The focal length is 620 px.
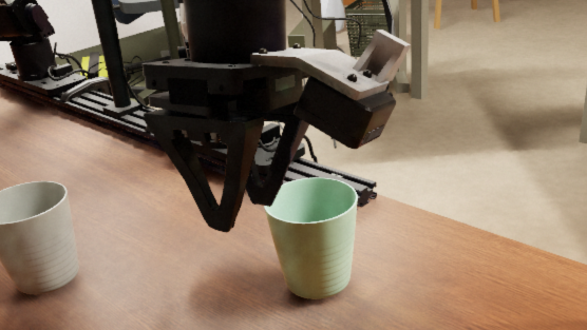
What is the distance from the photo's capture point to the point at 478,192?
2145 mm

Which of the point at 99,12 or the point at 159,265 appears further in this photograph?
the point at 99,12

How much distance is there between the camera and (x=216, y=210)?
37.8 cm

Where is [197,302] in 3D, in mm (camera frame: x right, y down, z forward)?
(-82, 119, 535)

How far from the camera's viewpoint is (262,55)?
1.126ft

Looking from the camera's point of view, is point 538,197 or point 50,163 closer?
point 50,163

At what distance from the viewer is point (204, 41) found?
0.356 metres

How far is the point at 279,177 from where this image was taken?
41.6 cm

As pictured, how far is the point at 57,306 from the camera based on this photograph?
21.64 inches

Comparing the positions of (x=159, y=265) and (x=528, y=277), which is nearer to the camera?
(x=528, y=277)

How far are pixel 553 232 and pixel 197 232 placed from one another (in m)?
1.534

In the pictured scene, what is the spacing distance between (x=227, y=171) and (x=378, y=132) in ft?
0.290

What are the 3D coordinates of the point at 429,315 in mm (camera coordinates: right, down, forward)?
(109, 121, 489)

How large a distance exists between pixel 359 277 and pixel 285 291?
0.066 m

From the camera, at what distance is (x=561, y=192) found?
209.1 cm

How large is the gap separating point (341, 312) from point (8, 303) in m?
0.300

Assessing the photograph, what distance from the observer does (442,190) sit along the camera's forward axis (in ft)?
7.160

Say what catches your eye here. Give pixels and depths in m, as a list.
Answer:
- mint green cup [320,217]: 0.551 m
- light grey cup [23,217]: 0.592 m
